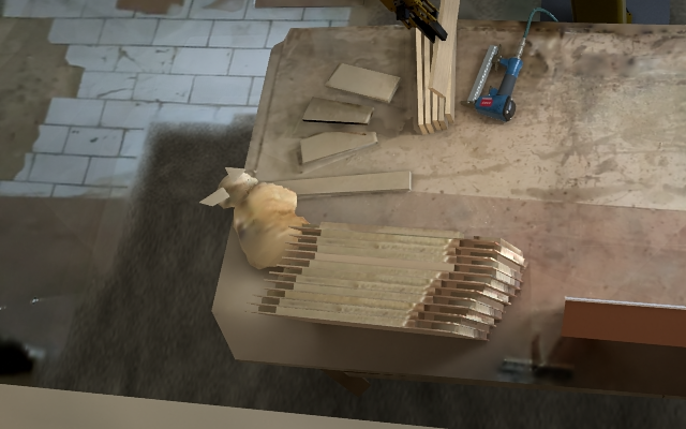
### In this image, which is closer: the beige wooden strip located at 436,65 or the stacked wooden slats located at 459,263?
stacked wooden slats

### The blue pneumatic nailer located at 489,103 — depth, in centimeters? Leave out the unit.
255

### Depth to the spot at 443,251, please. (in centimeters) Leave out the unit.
202

